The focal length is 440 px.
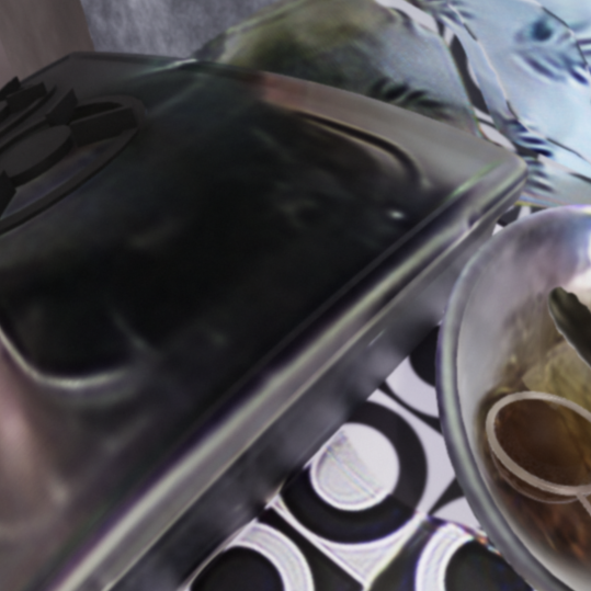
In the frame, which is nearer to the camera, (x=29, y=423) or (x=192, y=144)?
(x=29, y=423)

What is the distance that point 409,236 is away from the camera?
0.643 feet

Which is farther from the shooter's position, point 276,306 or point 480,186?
point 480,186

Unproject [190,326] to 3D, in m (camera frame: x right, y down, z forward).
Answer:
(-0.044, 0.012, 0.181)

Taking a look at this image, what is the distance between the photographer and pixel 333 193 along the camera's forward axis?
0.229 metres

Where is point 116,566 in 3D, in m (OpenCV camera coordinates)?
(-0.062, 0.083, 0.117)

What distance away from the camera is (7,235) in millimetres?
260

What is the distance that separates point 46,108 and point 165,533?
1.593ft

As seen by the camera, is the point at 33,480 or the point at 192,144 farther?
the point at 192,144

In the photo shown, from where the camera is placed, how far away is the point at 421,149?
25.3 cm

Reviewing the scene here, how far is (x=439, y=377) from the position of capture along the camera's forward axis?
0.556ft

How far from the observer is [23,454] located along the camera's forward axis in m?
0.152

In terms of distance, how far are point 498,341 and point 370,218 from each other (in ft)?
0.315

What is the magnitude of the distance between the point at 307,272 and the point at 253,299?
2.6 centimetres

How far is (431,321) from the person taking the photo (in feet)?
0.926

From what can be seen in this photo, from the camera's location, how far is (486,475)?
20.1 cm

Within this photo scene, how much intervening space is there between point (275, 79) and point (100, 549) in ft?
1.119

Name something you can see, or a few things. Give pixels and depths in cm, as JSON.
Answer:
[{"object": "small strainer", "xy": [541, 468], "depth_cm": 21.3}]
